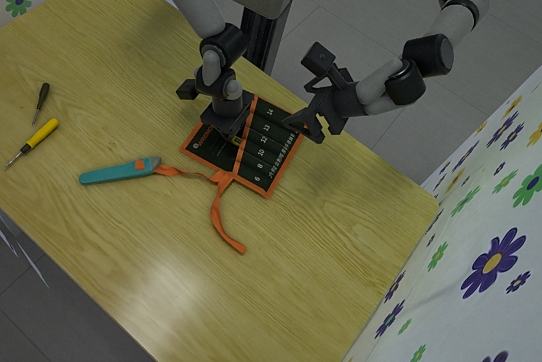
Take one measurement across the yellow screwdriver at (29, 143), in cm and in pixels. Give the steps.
True size ≈ 13.5 cm
Edges: (3, 169), (56, 119)
Apparent size = √((56 - 3)² + (169 - 119)²) = 73 px
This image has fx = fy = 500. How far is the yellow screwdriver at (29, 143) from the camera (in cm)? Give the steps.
Depth = focal length × true size / apparent size = 500 × 13.5 / 73 = 92.5 cm
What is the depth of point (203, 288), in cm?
87.5
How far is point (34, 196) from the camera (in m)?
0.921
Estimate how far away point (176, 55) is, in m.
1.137
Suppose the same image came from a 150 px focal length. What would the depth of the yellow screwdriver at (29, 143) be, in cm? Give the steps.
Depth = focal length × true size / apparent size = 150 × 13.5 / 73 = 27.7 cm
